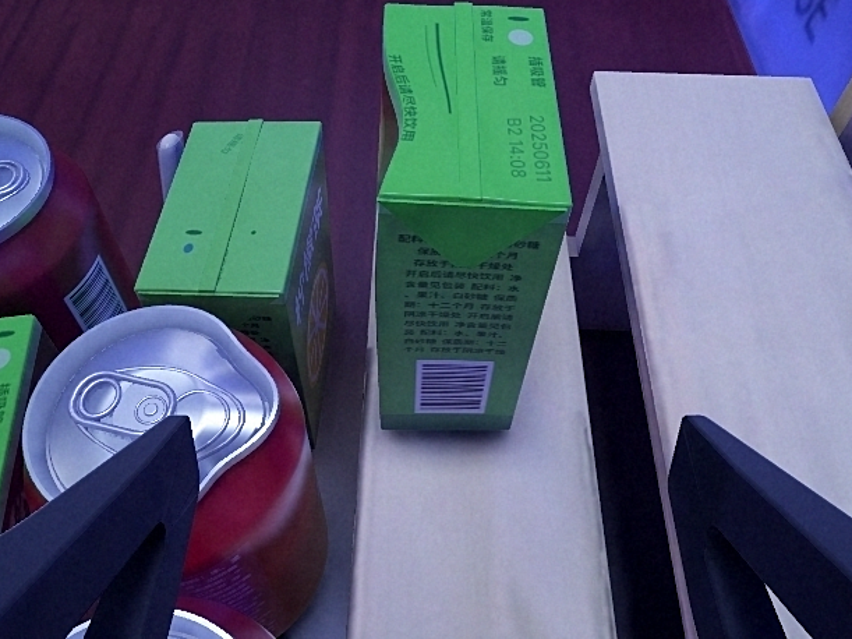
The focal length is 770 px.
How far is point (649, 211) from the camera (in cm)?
21.0
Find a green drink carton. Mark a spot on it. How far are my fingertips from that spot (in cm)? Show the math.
Where the fingertips would meet: pixel (431, 449), depth ≈ 11.1 cm
Green drink carton: pixel (488, 95), depth ≈ 16.7 cm
Forward = object depth - fingertip depth = 16.7 - 11.1 = 5.6 cm
Right of the fingertips ≈ 1.4 cm
Down from the fingertips ≈ -6.2 cm
Distance = sqrt(forward^2 + right^2 + down^2) = sqrt(5.6^2 + 1.4^2 + (-6.2)^2) = 8.5 cm
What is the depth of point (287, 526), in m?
0.191
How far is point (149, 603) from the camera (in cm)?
9.6
